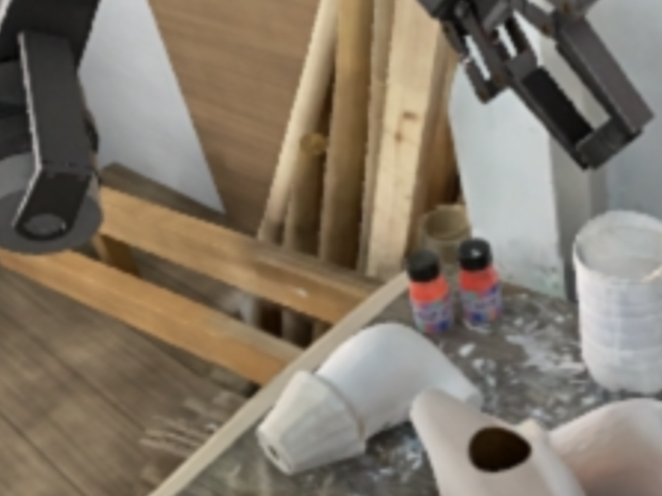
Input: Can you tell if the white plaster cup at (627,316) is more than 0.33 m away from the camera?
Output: yes
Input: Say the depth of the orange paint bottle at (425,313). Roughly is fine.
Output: about 0.9 m
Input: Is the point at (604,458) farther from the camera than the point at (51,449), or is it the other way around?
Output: the point at (51,449)
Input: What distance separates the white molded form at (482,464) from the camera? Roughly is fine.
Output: about 0.6 m
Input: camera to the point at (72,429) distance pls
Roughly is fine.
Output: about 1.7 m
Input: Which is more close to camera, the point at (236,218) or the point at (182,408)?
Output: the point at (182,408)
